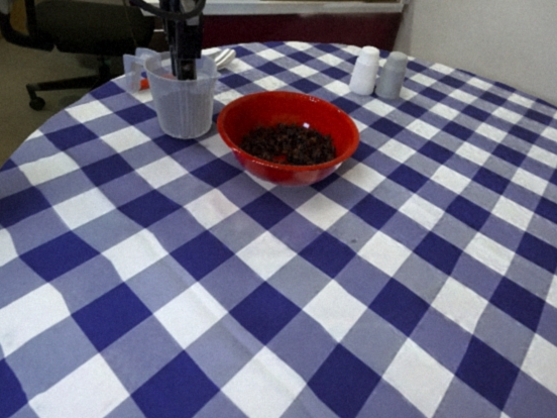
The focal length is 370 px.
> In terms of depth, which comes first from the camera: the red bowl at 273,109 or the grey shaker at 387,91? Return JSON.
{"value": "red bowl"}
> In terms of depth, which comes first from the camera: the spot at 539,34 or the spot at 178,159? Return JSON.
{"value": "spot at 178,159"}
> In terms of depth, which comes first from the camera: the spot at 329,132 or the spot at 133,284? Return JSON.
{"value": "spot at 133,284"}
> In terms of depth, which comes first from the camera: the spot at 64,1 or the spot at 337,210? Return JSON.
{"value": "spot at 337,210"}
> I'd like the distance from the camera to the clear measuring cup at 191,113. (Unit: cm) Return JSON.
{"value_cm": 44.5}
